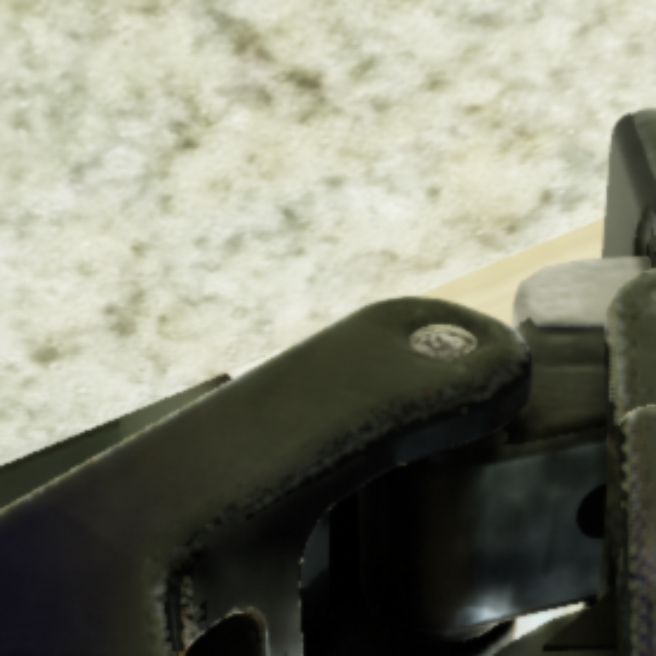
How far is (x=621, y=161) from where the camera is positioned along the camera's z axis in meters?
0.160

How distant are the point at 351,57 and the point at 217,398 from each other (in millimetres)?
326

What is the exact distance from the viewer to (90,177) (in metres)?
0.463

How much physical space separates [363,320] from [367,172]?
34.0 cm

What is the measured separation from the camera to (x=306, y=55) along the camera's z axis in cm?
43.3

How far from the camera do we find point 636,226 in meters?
0.150

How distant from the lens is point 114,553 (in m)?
0.099

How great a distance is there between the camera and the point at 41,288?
19.49 inches

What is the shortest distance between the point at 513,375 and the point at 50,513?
0.110 ft

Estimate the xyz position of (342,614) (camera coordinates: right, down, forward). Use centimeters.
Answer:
(0.1, 2.1, 13.1)

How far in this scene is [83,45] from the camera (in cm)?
43.1

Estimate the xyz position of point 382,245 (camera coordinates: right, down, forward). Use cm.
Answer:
(1.5, -2.2, 48.2)

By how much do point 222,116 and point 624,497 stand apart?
1.172ft

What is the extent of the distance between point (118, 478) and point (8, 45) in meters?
0.340

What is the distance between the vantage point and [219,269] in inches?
19.25

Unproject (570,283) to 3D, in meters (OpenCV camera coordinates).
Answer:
(0.019, -0.004, 0.141)

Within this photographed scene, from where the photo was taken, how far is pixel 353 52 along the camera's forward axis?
43.2 cm
